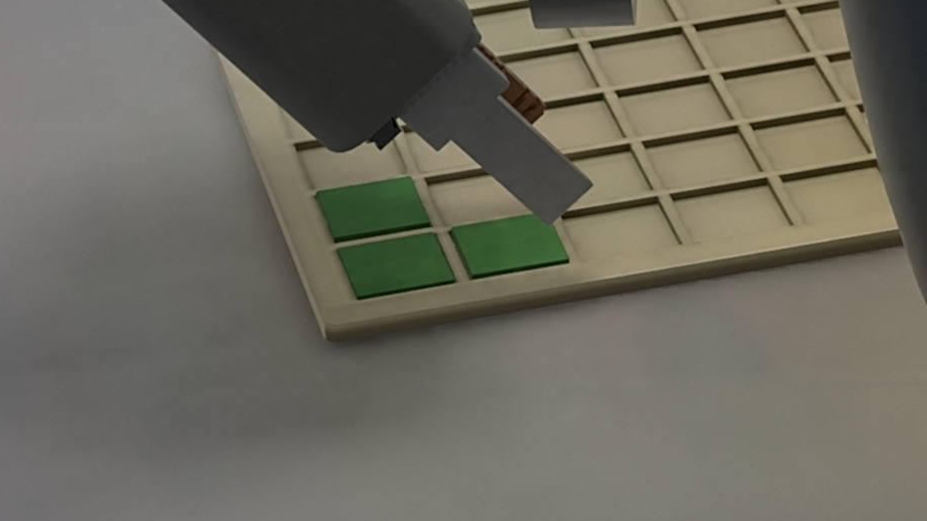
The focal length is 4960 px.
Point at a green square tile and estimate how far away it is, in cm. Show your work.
Position in the image: (411, 262)
Opposite edges: (346, 274), (444, 257)
Size in pixels = sqrt((444 - 346)**2 + (274 - 257)**2) = 99 px
Real size ~ 2.5 cm
Distance from the camera = focal length * real size / size in pixels = 4960 * 2.5 / 99 = 125.3 cm
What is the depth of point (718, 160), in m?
1.289
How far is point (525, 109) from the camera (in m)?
1.255
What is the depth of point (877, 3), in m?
0.736
